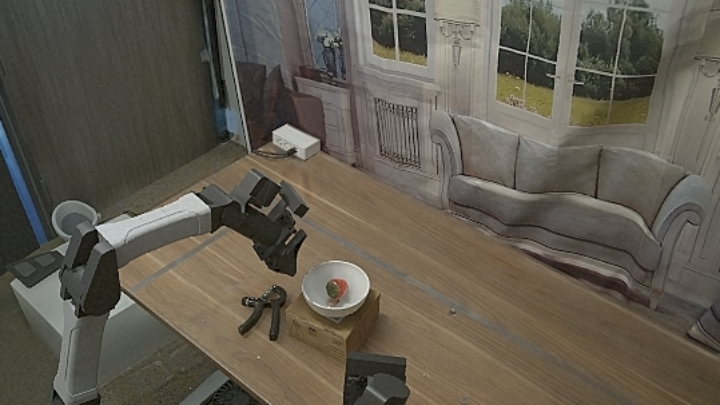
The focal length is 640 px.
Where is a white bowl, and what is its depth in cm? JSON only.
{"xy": [354, 297], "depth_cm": 138.1}
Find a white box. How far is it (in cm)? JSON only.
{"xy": [287, 134], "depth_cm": 198.1}
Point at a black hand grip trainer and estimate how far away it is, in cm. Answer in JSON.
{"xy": [277, 304], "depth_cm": 148.0}
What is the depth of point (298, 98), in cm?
193.9
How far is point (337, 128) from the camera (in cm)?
190.2
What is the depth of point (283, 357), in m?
1.39
